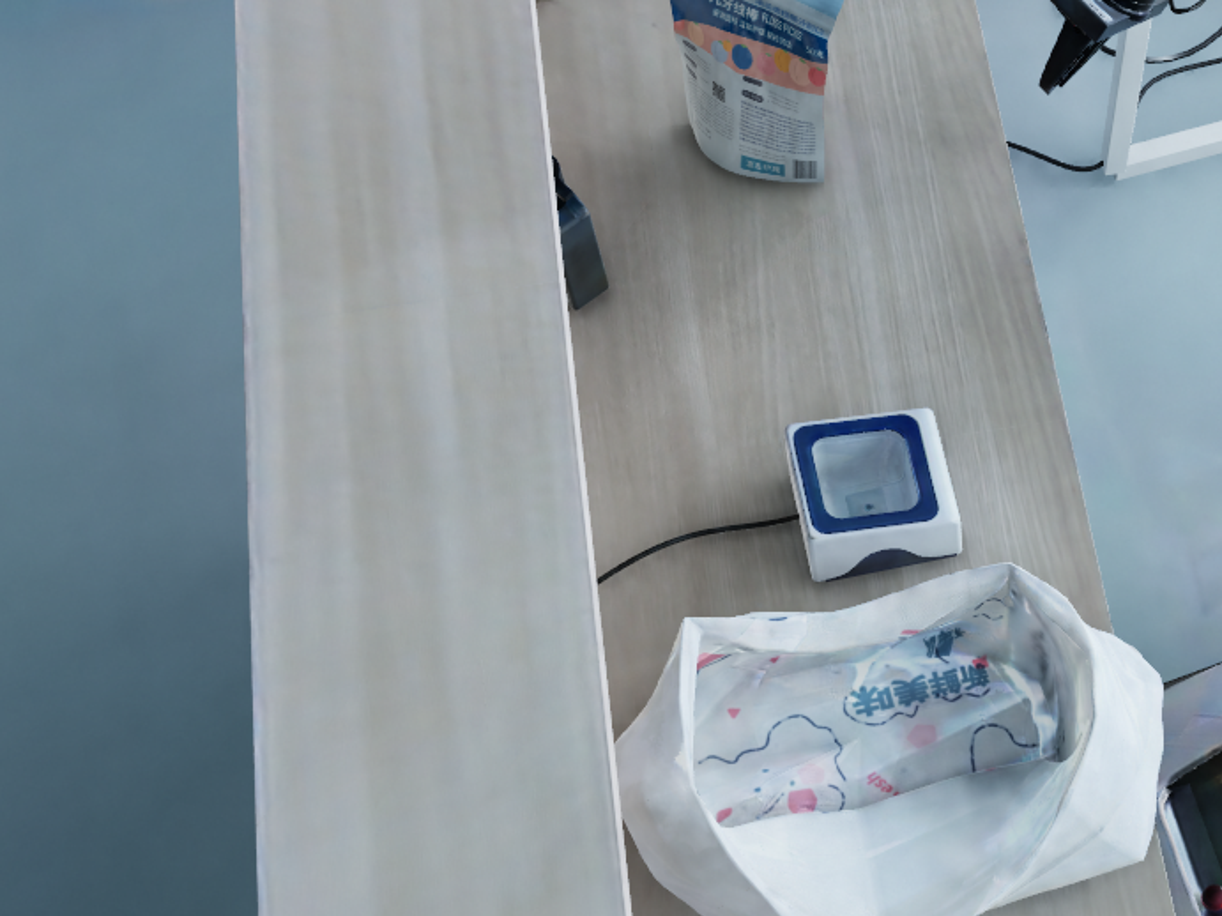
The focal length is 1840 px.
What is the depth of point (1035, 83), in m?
2.369
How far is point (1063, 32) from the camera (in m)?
1.347
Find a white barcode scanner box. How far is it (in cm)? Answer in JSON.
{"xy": [881, 506], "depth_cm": 126.4}
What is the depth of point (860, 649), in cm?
128.2
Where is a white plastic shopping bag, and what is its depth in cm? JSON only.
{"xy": [962, 752], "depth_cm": 125.9}
